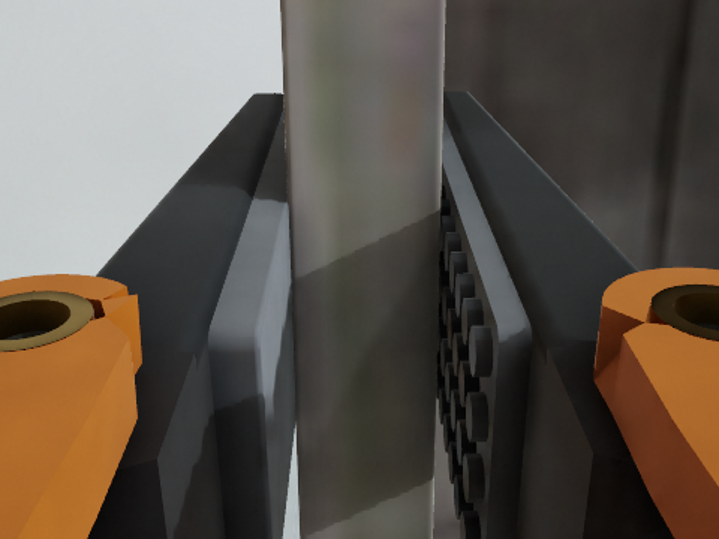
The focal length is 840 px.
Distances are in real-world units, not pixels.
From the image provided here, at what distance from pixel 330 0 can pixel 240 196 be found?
0.056 feet

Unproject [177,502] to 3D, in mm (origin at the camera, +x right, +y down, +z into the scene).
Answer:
(-9, 11, 40)

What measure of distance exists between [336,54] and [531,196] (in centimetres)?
1.9

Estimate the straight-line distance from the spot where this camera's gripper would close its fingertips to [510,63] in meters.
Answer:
0.039

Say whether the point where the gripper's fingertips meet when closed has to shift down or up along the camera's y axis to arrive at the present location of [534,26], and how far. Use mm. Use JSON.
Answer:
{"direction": "up", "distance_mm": 26}

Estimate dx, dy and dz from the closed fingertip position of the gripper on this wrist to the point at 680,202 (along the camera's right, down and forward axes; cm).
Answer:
(5.3, 0.0, 3.0)

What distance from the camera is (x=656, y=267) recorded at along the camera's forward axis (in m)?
0.142

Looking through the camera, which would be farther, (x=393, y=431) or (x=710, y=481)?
(x=393, y=431)

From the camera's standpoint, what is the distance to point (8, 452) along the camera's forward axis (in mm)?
29

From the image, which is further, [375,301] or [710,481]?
[375,301]

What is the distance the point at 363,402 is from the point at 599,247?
27 millimetres

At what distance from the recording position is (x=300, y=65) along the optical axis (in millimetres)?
66

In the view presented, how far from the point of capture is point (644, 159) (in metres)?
0.136

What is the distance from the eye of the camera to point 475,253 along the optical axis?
59 millimetres

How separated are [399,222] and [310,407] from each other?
19 mm

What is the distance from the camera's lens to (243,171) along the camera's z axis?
0.244 ft

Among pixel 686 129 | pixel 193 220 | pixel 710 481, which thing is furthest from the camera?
pixel 686 129

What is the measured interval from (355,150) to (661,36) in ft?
0.268

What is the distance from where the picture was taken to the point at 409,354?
0.242 ft

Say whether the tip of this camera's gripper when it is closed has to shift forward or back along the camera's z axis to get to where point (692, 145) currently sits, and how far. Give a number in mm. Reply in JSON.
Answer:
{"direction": "forward", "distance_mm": 27}

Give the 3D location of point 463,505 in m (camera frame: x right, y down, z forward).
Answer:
(0.007, 0.017, 0.060)

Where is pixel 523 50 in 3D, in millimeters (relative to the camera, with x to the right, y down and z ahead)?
(25, -34, 130)

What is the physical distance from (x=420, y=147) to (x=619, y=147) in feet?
0.253

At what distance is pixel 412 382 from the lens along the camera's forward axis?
0.075m

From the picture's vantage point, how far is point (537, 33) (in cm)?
12.9

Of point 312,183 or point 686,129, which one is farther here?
point 686,129

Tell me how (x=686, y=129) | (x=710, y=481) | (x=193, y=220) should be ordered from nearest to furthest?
(x=710, y=481)
(x=193, y=220)
(x=686, y=129)
